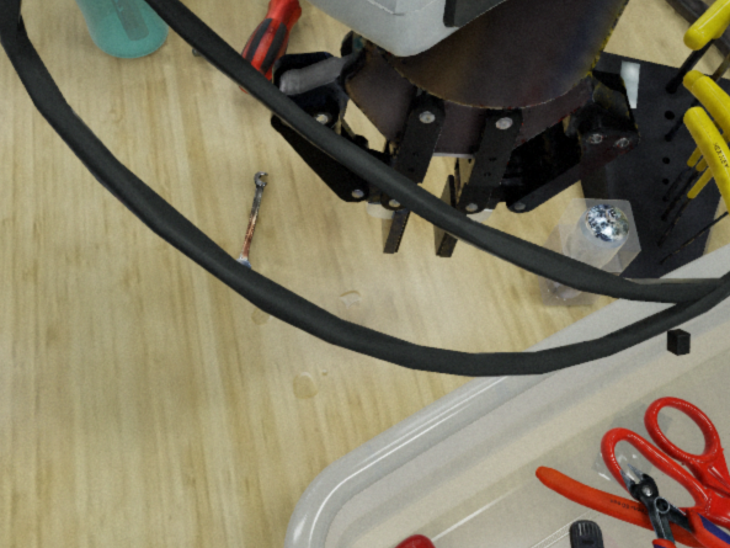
Input: distance the red pliers located at <660, 521> and the small wrench located at <244, 250>
Output: Around 0.308 meters
Input: distance the spot at pixel <464, 320> and the large yellow hex key located at <701, 35>
Output: Around 0.228 meters
Input: distance the small yellow hex key located at <721, 171> and the red scissors located at <725, 512>
Output: Around 0.200 meters
Input: distance the spot at pixel <324, 451> and the spot at pixel <688, 510>
Output: Around 0.212 meters
Input: distance the spot at pixel <86, 389> and the spot at pixel <273, 374>
Output: Around 0.115 meters
Input: distance the spot at pixel <49, 522> and the spot at pixel <473, 123>
Output: Around 0.321 meters
Input: Is it the red pliers located at <660, 521> or the small wrench located at <244, 250> that's closer to the camera?
Output: The red pliers
Input: What is the distance between the camera and the small yellow hex key located at <721, 171>?
Output: Around 0.379 meters
